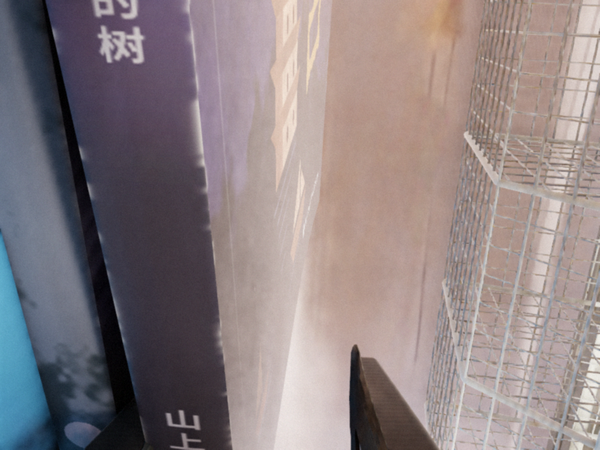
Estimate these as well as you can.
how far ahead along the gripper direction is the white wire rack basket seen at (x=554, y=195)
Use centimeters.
13.4 cm

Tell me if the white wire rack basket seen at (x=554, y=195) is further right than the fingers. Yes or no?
yes

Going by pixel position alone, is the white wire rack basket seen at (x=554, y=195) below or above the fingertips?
above

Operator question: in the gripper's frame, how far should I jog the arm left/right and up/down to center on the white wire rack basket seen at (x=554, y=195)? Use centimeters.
11.3 cm right / 3.1 cm down

